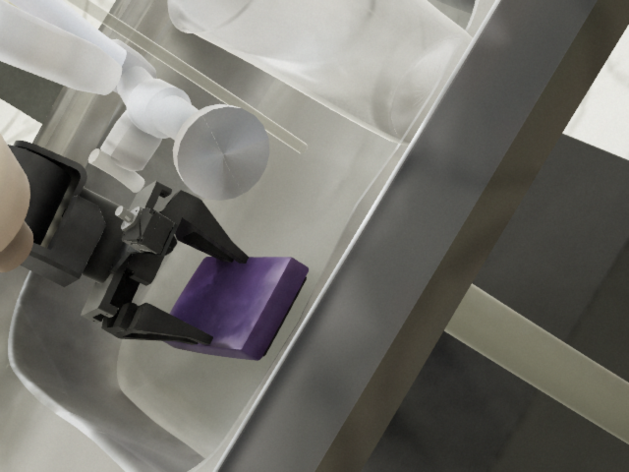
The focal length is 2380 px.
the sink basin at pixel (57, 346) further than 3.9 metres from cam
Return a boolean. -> False
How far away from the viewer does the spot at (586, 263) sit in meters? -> 2.38 metres.
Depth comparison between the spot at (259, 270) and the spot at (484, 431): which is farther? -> The spot at (484, 431).
